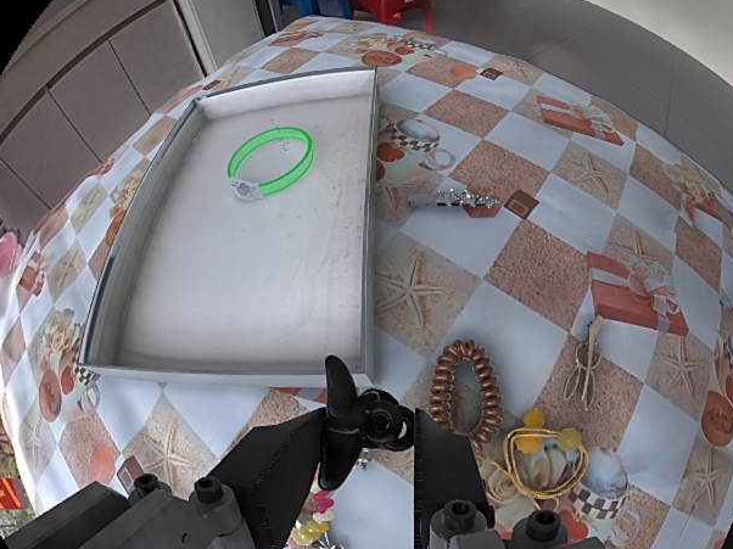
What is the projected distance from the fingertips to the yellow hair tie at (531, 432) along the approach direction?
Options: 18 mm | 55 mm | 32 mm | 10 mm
55 mm
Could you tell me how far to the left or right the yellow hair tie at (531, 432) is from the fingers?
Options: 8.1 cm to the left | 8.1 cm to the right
8.1 cm to the right
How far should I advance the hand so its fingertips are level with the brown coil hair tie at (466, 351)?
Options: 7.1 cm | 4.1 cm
7.1 cm
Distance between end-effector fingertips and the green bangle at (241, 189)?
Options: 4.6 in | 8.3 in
8.3 in
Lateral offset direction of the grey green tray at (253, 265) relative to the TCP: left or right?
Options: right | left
left
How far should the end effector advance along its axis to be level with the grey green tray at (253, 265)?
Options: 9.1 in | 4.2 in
4.2 in
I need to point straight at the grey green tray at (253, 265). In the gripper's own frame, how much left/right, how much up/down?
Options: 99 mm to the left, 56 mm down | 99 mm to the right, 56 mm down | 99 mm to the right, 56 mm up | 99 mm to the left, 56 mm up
99 mm to the left, 56 mm up
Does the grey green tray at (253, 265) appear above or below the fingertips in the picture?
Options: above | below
above
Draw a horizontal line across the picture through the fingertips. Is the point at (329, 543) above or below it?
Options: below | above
below
